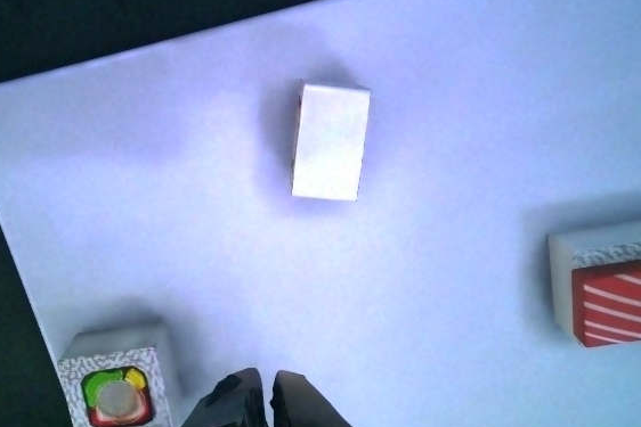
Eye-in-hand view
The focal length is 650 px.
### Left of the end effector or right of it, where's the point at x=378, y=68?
Right

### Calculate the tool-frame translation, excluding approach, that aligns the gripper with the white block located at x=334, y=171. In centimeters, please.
Right by 2.0 centimetres; up by 4.3 centimetres

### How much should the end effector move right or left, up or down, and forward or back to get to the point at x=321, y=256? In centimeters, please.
Right by 1.9 centimetres; up by 0.0 centimetres; forward by 9.0 centimetres

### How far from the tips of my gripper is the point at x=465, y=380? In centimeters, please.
~12.9 centimetres

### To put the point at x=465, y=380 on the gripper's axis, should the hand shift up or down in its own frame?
Down

